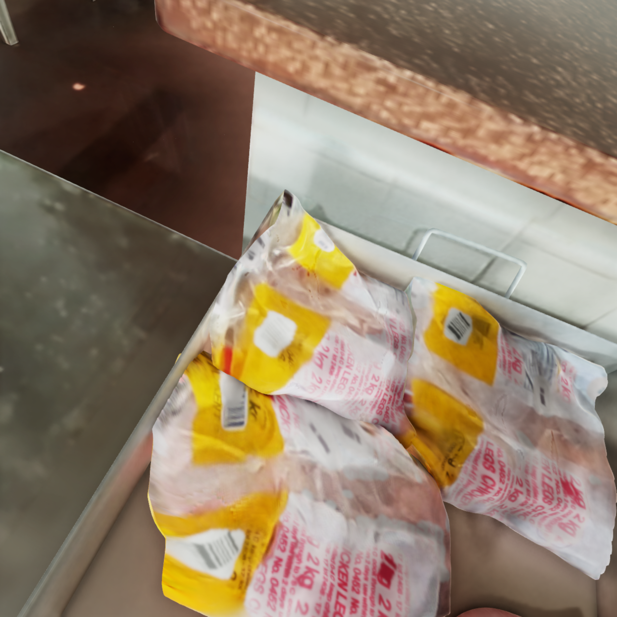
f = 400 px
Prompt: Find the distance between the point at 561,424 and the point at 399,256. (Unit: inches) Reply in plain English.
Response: About 8.7 inches, straight-line.

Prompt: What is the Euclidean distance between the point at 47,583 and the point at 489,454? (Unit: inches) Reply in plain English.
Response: Around 12.9 inches.

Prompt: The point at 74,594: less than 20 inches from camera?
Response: yes

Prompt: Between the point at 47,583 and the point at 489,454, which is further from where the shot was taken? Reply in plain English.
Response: The point at 489,454 is farther.

